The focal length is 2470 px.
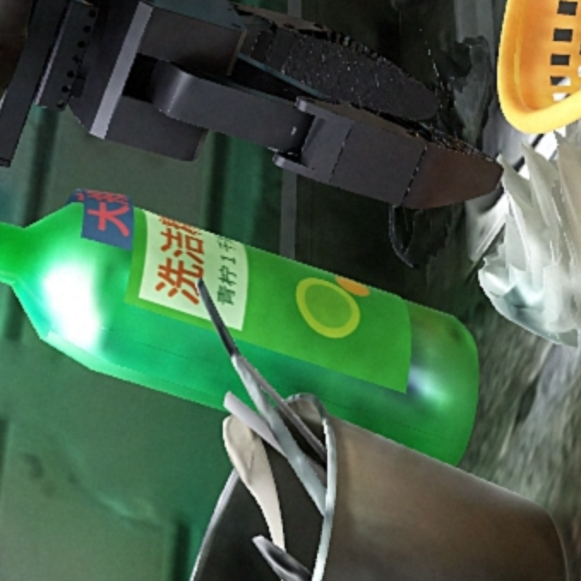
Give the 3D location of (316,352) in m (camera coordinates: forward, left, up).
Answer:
(1.067, -0.011, -0.027)

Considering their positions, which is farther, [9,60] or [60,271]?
[60,271]

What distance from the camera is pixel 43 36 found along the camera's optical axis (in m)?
0.903

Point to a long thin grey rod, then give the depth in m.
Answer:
(307, 473), 0.972 m

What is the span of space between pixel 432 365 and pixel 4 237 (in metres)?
0.195

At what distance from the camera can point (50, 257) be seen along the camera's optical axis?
104.8 centimetres

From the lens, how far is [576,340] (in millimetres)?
996

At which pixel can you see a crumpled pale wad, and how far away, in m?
(533, 263), 0.988 m

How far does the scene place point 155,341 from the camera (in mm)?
1044

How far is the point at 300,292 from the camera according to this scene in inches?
42.60

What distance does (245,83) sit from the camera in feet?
3.031

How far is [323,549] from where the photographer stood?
0.885 m

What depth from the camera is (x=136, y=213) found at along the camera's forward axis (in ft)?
3.537

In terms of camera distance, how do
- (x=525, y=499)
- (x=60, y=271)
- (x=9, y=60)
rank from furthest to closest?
(x=60, y=271) > (x=525, y=499) > (x=9, y=60)

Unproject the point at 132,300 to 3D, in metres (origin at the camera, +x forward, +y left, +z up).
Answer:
(1.042, 0.066, -0.004)

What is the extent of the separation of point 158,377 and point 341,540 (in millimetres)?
180

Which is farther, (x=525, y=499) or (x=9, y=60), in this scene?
(x=525, y=499)

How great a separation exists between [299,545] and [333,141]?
0.204 metres

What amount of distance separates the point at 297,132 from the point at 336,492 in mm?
132
